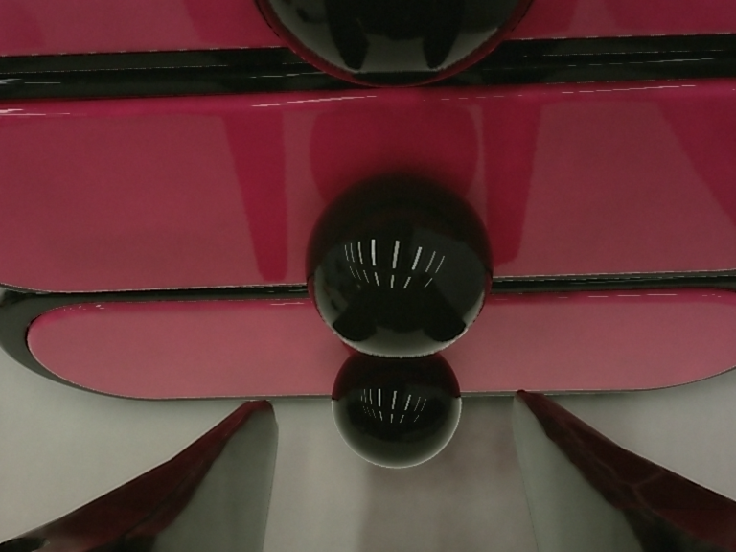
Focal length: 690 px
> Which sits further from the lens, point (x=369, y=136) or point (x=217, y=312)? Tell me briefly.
Farther: point (x=217, y=312)
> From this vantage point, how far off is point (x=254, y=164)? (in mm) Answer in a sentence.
That's 110 mm.
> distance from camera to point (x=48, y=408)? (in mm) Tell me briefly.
Around 204 mm.
